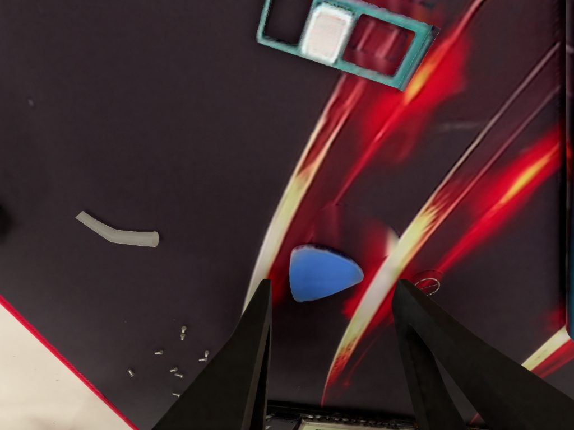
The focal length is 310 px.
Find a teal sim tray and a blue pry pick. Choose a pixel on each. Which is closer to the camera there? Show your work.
Teal sim tray: at (324, 27), depth: about 7.2 cm
Blue pry pick: at (321, 268), depth: about 11.7 cm
Depths: 7.2 < 11.7
Closer: teal sim tray
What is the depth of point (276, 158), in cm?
9.3
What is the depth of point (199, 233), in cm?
11.0
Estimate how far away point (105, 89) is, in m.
0.082
